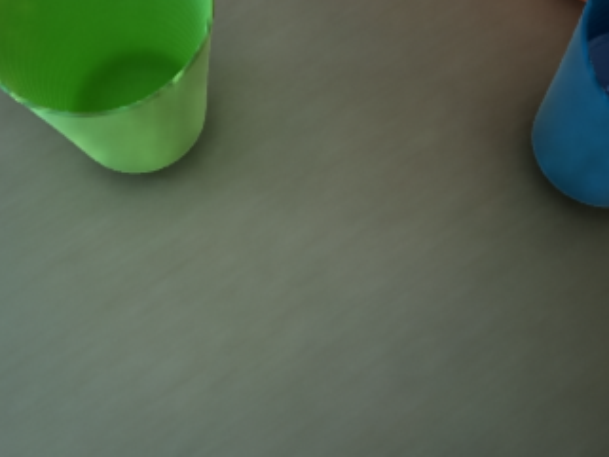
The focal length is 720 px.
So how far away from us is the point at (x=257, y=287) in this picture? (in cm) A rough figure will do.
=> approximately 29 cm
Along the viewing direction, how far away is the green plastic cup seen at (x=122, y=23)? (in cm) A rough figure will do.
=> approximately 29 cm
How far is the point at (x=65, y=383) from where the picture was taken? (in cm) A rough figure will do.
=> approximately 28 cm
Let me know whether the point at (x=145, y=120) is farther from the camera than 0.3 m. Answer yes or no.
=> no
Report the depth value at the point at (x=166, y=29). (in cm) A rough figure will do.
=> approximately 29 cm
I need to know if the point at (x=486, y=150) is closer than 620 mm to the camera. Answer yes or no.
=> yes
